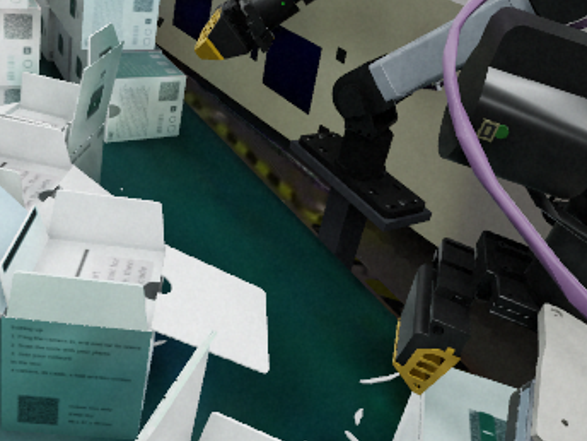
The range from the camera to point column 52, row 19 is 88 centimetres.
The depth at point column 132, row 120 is 75 centimetres.
The camera sees point column 405, row 62 at a depth of 68 centimetres.
The camera sees point column 125, row 117 at a depth of 74 centimetres.
The image puts point column 92, row 146 at a depth of 57 centimetres.
The range from the camera to point column 133, row 342 is 38 centimetres.
From the viewpoint of this photo, point column 67, row 352 is 38 centimetres away.
